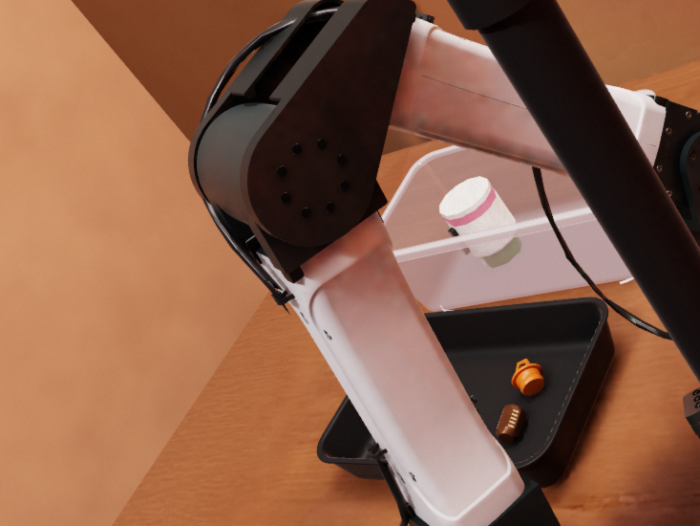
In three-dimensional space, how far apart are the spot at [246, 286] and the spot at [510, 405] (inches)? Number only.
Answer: 37.1
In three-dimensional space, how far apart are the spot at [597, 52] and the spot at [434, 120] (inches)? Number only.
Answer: 31.0
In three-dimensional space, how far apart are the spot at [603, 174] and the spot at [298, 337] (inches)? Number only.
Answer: 37.5
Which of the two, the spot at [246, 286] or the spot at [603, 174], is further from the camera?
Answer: spot at [246, 286]
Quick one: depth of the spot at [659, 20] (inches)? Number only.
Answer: 45.4
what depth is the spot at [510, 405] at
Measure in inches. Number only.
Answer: 34.2
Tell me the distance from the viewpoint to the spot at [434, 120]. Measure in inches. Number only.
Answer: 19.9
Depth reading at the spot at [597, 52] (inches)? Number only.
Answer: 48.1
